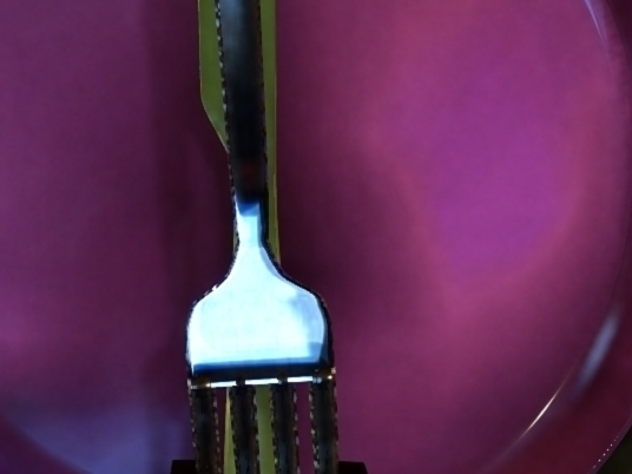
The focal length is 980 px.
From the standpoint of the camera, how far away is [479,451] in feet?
0.756

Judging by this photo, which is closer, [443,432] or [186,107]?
[186,107]

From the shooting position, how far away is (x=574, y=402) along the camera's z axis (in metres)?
0.226

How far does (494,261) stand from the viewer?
0.222m

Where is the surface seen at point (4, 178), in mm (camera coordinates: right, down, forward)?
(-65, -12, 200)

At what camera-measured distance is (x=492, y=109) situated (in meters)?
0.215

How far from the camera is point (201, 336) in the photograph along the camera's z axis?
17.5 centimetres

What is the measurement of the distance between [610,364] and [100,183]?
0.119 metres

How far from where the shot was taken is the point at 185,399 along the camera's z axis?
216 mm

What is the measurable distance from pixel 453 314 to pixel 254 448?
0.065 m

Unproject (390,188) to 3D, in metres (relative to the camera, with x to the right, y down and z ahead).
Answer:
(0.016, -0.011, 0.214)

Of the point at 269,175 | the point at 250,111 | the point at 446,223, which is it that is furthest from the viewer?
the point at 446,223

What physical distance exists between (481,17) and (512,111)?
21 millimetres

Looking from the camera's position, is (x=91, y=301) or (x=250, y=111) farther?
(x=91, y=301)

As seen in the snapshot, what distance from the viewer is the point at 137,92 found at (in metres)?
0.201

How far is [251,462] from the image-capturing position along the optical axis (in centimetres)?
17.8

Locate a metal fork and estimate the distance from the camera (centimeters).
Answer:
(226, 350), 17.7 centimeters
